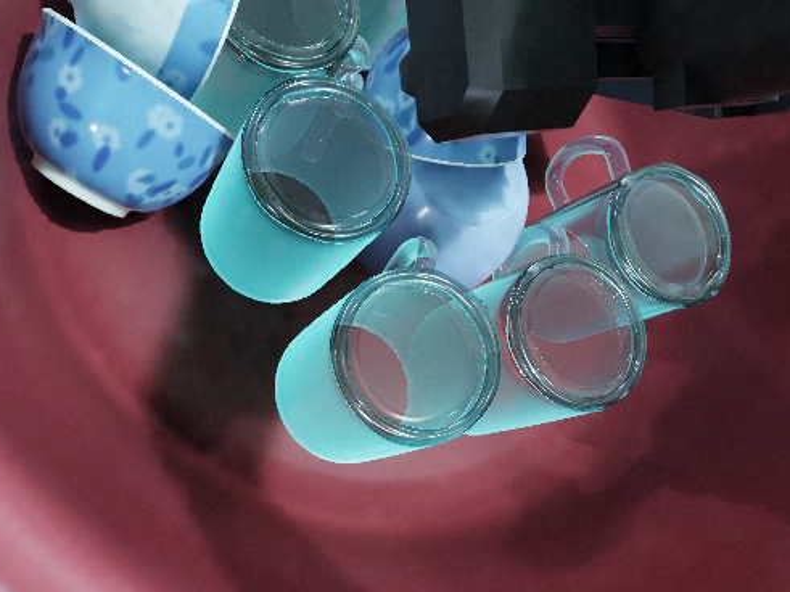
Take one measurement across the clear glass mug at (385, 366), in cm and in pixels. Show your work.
Real span ≈ 5.9 cm
Edge pixels: (333, 305), (449, 440)
Span in the image = √((449 - 333)² + (440 - 305)²) = 178 px
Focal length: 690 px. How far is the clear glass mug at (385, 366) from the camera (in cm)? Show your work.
Depth = focal length · real span / span in the image = 690 · 5.9 / 178 = 22.9 cm
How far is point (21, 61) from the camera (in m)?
0.261
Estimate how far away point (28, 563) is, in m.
0.126
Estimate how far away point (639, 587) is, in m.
0.227
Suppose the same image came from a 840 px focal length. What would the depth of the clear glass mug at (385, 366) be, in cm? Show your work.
Depth = focal length · real span / span in the image = 840 · 5.9 / 178 = 27.8 cm
